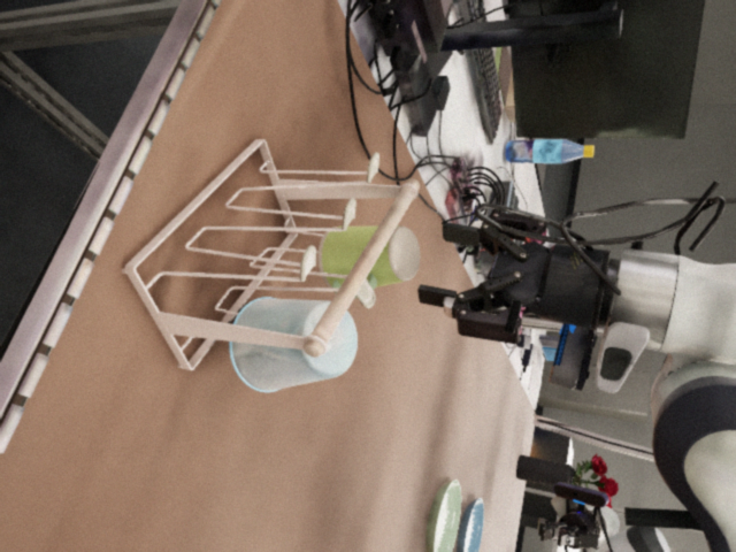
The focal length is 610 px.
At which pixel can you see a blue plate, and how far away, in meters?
(476,511), 1.725 meters

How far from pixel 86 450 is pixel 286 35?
1.594ft

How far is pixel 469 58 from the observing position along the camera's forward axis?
133.1cm

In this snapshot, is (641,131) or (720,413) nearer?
(720,413)

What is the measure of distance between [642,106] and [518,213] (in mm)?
738

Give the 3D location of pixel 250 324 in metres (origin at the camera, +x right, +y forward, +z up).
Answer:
(-0.108, 0.555, -0.045)

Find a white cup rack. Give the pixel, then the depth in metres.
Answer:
(353, 189), 0.649 metres

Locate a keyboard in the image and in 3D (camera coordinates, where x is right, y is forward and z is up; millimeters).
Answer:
(490, 97), at (294, 1461, 429)

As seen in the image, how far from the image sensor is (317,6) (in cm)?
75.5

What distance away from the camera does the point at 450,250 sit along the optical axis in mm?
1327

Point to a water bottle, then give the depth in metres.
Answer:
[519, 152], 1.722 metres

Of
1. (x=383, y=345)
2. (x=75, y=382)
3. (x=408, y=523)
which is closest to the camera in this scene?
(x=75, y=382)

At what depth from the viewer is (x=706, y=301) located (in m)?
0.502

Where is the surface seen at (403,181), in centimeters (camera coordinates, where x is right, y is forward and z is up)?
(6.1, 105.2, 16.4)

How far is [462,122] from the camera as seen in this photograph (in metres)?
1.358

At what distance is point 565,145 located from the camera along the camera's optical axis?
1.671 m

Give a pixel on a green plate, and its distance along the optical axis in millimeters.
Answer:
[443,519], 1446 millimeters

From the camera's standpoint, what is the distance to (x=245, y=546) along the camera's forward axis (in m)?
0.712

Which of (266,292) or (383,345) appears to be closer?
(266,292)

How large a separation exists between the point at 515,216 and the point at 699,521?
316 mm

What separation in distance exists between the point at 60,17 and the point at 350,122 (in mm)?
422

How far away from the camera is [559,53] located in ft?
3.606
